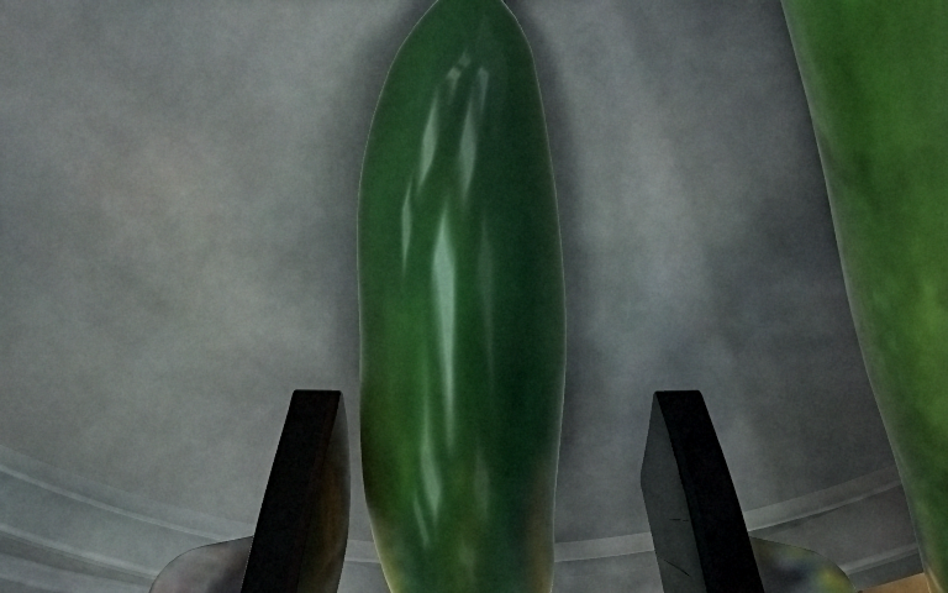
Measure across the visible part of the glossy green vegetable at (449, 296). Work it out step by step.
Physical size ≈ 2.9 cm
Opposite edges: (358, 298), (565, 295)
Size in pixels = sqrt((565 - 358)^2 + (298 - 295)^2) = 207 px
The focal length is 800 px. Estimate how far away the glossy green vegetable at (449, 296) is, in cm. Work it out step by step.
Depth = focal length * physical size / size in pixels = 800 * 2.9 / 207 = 11.2 cm
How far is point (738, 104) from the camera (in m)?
0.110
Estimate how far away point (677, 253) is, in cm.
12.5
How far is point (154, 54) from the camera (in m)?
0.106
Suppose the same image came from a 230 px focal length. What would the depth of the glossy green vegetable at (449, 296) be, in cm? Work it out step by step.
Depth = focal length * physical size / size in pixels = 230 * 2.9 / 207 = 3.2 cm
